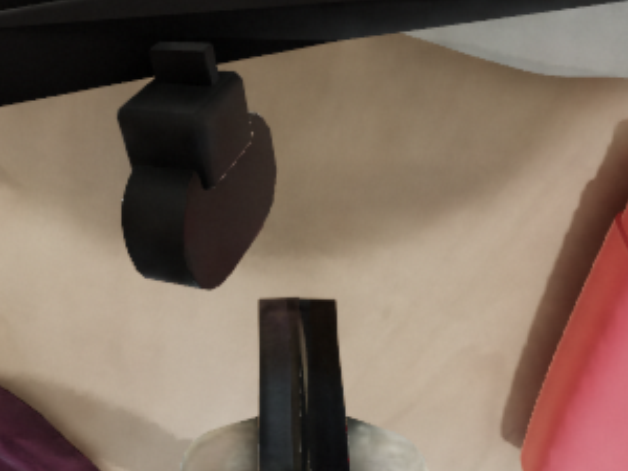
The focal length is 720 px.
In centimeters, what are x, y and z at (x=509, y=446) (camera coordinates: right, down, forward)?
(5.5, 6.0, 21.3)

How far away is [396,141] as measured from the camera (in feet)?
0.44

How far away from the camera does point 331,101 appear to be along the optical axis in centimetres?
12.9

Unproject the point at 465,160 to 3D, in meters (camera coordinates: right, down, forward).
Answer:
(0.029, -0.014, 0.139)

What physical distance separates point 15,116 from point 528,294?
115 millimetres

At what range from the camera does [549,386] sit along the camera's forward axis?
0.18 meters

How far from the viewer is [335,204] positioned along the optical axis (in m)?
0.15

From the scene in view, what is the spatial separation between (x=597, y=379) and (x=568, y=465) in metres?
0.03

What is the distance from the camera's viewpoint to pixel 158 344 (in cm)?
18.0

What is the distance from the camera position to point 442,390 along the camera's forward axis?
19.3 centimetres

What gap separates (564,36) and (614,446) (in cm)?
10.2

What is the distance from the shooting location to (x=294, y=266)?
0.16m

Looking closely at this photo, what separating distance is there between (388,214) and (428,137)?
21mm

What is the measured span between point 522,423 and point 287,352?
4.28 inches

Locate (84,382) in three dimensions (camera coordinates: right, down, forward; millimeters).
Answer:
(-62, 39, 192)

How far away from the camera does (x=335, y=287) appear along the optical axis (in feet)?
0.54

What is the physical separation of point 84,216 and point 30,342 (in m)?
0.05

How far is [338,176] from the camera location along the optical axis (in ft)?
0.46
